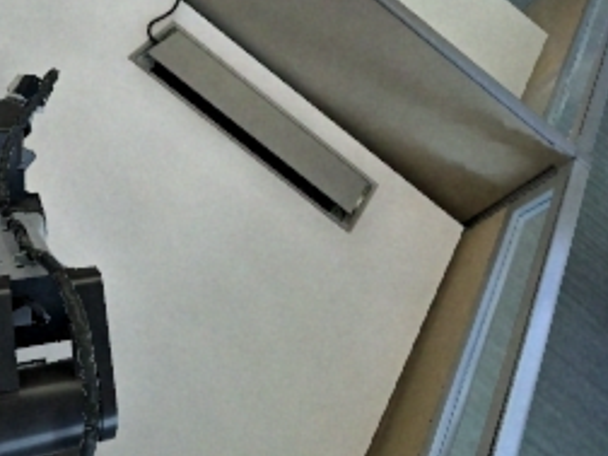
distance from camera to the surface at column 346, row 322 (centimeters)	104.3
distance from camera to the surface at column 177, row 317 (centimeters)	92.2
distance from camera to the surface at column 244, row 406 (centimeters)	91.4
